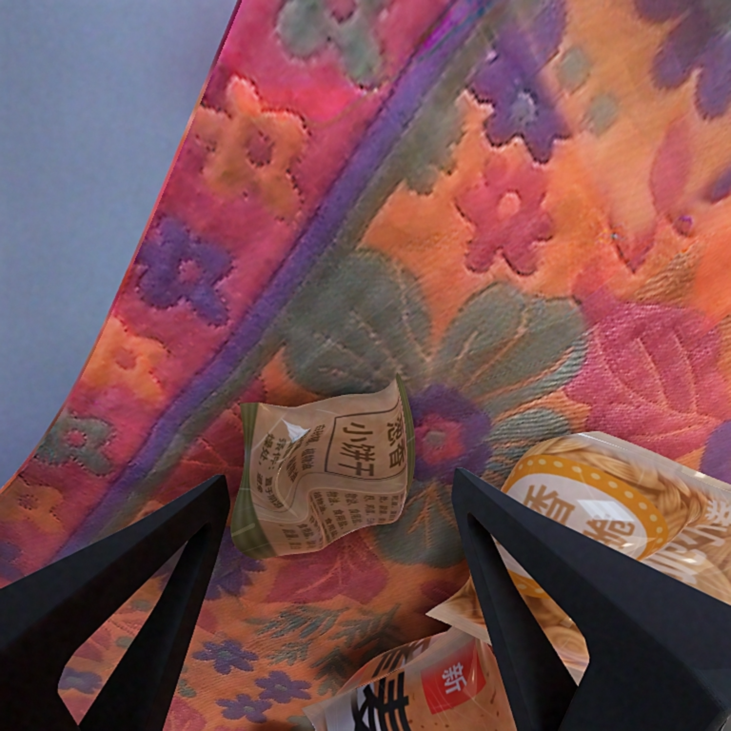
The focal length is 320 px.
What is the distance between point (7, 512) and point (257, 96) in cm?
17.4

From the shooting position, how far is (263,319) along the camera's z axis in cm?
10.3

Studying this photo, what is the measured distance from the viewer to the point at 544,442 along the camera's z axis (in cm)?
12.4

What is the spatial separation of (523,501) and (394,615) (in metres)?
0.103

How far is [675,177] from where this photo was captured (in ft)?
0.303

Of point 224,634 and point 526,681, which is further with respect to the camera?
point 224,634

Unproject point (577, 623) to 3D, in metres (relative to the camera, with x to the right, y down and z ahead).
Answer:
(0.037, 0.045, 0.055)

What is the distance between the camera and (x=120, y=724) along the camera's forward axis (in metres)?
0.068

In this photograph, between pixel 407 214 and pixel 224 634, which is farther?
pixel 224 634

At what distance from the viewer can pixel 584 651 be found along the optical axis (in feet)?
0.326

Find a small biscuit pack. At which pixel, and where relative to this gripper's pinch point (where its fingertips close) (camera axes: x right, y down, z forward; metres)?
(338, 450), offset (0.000, -0.016, -0.014)

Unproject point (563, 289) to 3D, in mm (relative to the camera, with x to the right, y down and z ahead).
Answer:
(64, -25, 103)

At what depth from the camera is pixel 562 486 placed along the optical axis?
4.21 inches

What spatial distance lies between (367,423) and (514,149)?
0.290 feet

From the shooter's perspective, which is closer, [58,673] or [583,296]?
[58,673]

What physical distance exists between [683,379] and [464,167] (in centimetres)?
11.2

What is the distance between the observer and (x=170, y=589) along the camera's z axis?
8.5cm

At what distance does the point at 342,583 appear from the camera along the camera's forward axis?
14.9 centimetres
